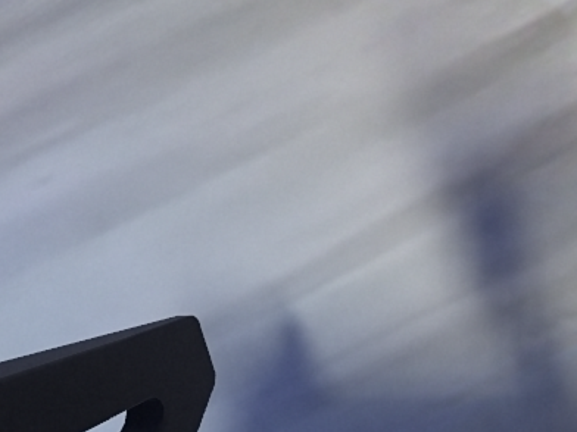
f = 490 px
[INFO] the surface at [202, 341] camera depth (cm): 9.3
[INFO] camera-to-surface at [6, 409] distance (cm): 6.0
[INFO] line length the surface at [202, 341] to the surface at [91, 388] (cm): 2.5
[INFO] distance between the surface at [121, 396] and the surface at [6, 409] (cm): 1.6
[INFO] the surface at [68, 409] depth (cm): 6.7
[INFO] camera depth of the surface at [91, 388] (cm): 7.0
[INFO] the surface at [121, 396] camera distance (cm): 7.4
